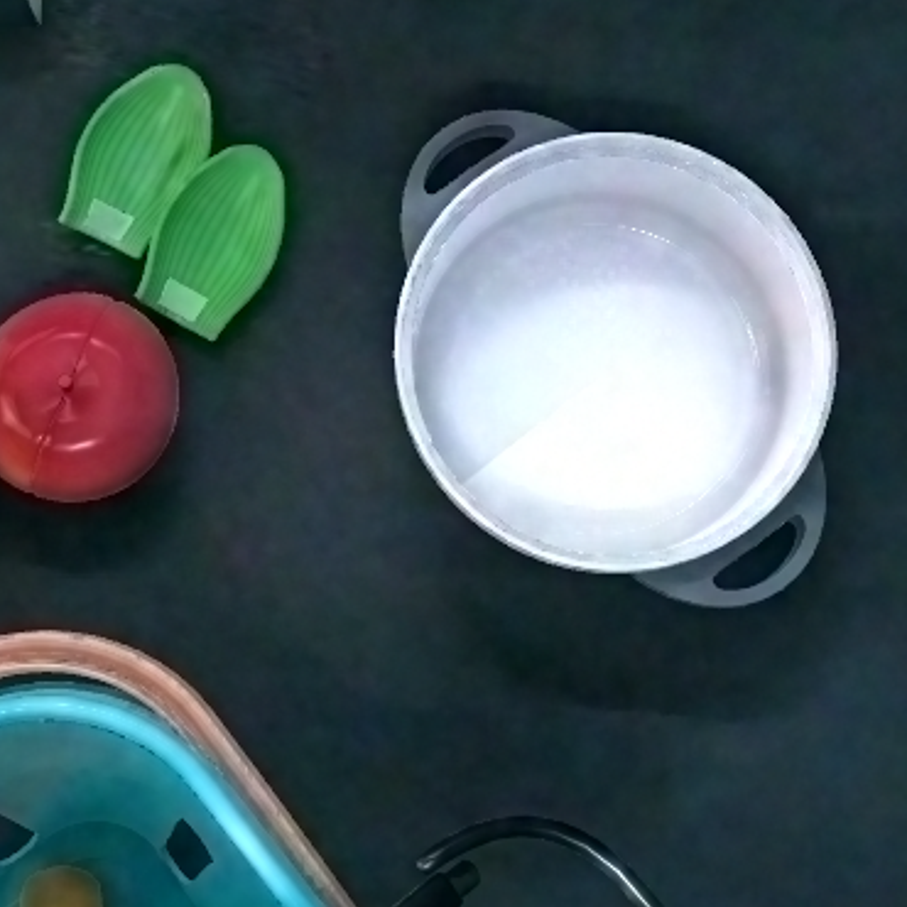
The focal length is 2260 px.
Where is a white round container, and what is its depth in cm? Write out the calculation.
Location: (675, 295)
Opposite edges: (394, 342), (835, 376)
Size in pixels = sqrt((835 - 394)^2 + (376 - 342)^2) = 442 px
Physical size ≈ 11.8 cm
Distance = focal length * physical size / size in pixels = 2260 * 11.8 / 442 = 60.3 cm
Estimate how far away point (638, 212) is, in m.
0.651
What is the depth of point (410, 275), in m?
0.590
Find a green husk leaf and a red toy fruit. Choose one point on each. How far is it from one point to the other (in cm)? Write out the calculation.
Green husk leaf: at (189, 251), depth ≈ 63.7 cm
Red toy fruit: at (94, 410), depth ≈ 59.1 cm
Difference across the image ≈ 4.5 cm
Depth difference = 63.7 - 59.1 = 4.6 cm
Total distance = sqrt(difference across the image^2 + depth difference^2) = sqrt(4.5^2 + 4.6^2) = 6.4 cm
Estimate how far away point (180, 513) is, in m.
0.628
